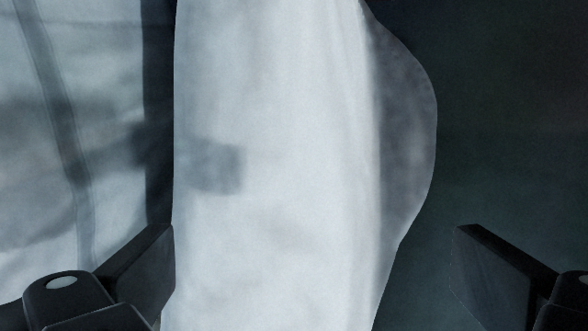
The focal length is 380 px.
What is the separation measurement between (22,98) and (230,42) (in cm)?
7.6

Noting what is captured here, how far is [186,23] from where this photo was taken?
0.537ft

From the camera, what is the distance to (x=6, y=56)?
0.117m

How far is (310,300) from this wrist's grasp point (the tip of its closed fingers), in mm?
103

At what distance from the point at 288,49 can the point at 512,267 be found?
0.370ft

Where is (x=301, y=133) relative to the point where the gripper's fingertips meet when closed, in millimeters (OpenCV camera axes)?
(-3, -40, 43)

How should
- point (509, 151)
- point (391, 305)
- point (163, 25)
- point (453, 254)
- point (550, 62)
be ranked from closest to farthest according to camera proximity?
point (453, 254)
point (163, 25)
point (550, 62)
point (509, 151)
point (391, 305)

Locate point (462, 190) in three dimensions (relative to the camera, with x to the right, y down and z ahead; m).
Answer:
(0.477, 0.072, 1.063)

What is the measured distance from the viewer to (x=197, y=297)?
18.2cm

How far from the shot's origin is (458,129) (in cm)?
101.7

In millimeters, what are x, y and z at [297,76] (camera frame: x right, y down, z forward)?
(1, -38, 161)

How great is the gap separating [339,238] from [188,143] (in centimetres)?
11.2

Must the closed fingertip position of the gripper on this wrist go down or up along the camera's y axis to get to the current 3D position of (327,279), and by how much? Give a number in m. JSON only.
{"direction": "down", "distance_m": 0.043}

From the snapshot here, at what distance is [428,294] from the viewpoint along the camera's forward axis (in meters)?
1.187

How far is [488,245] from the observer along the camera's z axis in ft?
0.312

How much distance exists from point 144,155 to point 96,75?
0.046m

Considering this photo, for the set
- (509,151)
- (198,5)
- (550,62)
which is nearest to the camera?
(198,5)

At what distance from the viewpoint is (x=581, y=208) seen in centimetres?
99.5

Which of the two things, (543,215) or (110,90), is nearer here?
(110,90)

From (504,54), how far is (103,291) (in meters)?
1.077

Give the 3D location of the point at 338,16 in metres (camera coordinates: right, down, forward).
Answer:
(0.023, -0.076, 0.190)

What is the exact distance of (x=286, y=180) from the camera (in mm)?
175

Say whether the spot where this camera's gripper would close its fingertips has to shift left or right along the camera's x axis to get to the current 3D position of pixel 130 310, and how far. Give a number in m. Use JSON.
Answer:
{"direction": "left", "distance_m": 0.029}

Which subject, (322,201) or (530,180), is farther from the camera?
(530,180)

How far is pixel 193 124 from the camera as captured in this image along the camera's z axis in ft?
0.550

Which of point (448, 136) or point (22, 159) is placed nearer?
point (22, 159)

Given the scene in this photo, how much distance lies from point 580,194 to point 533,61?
37.5 centimetres
